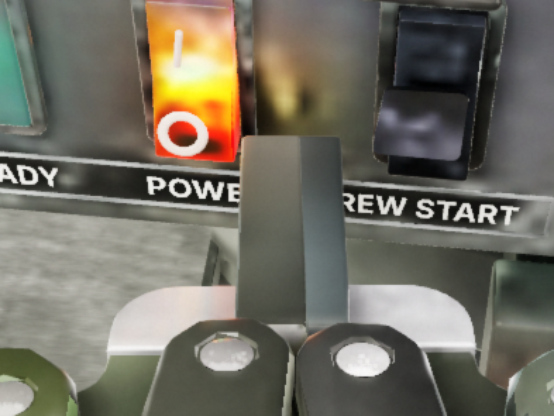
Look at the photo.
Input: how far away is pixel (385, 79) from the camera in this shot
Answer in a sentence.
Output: From where the picture was taken, pixel (385, 79) is about 15.5 cm away.
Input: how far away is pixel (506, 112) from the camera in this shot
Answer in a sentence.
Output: From where the picture was taken, pixel (506, 112) is about 16.0 cm away.
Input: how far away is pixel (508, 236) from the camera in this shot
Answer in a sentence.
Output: From where the picture was taken, pixel (508, 236) is about 17.7 cm away.
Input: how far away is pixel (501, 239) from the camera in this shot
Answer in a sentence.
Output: From where the picture was taken, pixel (501, 239) is about 17.8 cm away.
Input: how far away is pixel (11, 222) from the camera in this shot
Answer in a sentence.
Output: From where the picture was taken, pixel (11, 222) is about 62.7 cm away.
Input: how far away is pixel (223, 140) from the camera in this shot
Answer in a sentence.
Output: From where the picture was taken, pixel (223, 140) is about 16.0 cm away.
